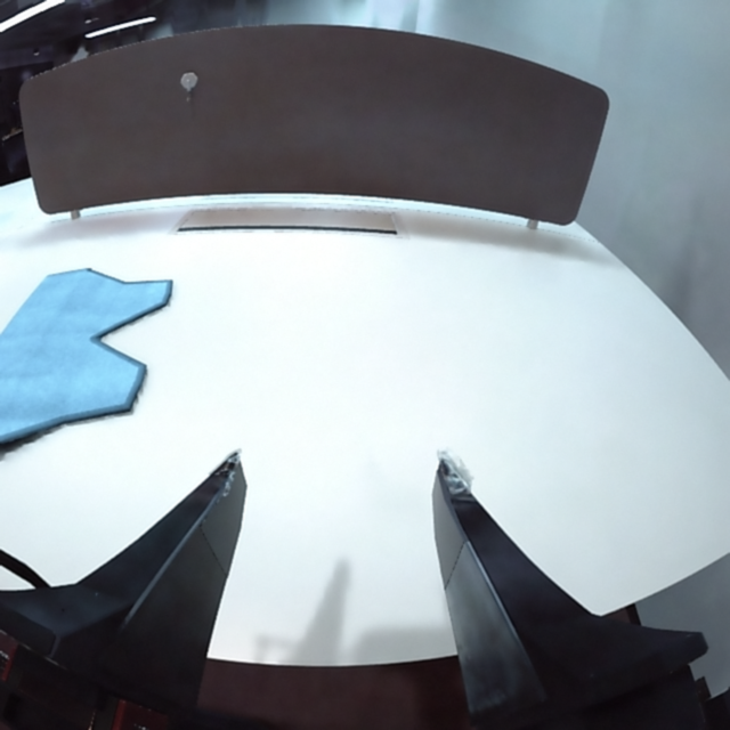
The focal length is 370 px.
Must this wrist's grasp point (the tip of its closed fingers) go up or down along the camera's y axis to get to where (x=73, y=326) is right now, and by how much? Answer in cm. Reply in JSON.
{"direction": "up", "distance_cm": 7.6}

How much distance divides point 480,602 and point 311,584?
16.6 centimetres

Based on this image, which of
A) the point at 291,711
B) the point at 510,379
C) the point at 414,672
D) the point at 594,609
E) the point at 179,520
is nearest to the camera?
the point at 179,520

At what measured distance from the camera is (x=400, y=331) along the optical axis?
1.274 feet

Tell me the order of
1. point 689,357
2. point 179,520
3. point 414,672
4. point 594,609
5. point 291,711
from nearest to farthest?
point 179,520 → point 594,609 → point 689,357 → point 291,711 → point 414,672

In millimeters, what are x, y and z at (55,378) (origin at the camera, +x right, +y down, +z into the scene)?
(-301, 13, 277)

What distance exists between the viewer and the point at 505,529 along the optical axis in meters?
0.234

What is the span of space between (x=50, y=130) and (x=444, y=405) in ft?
2.877

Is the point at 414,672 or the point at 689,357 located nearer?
the point at 689,357

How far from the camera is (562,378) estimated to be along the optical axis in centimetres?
35.9

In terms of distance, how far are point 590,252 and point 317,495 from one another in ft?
2.416

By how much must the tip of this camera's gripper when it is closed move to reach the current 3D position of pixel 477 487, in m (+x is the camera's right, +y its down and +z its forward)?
(0.091, 0.058, 0.151)

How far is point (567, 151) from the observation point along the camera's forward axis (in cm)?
58.4

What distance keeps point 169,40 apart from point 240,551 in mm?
744

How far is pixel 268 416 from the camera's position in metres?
0.290

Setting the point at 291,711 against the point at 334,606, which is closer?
the point at 334,606

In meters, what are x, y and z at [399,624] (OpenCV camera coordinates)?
(0.020, 0.153, 0.183)

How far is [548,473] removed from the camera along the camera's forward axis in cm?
27.0

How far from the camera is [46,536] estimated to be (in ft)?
0.590

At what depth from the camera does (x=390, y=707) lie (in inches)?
24.02

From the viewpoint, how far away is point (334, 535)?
0.224m

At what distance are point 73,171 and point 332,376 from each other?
2.387ft

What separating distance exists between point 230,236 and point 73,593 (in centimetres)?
56.2

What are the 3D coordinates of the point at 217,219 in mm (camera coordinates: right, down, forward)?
(-257, -253, 583)

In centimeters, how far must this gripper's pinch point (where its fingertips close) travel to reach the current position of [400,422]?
19.5

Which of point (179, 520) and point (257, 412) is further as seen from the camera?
point (257, 412)

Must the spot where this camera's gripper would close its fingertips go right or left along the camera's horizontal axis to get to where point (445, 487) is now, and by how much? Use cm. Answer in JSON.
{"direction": "right", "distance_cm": 2.9}
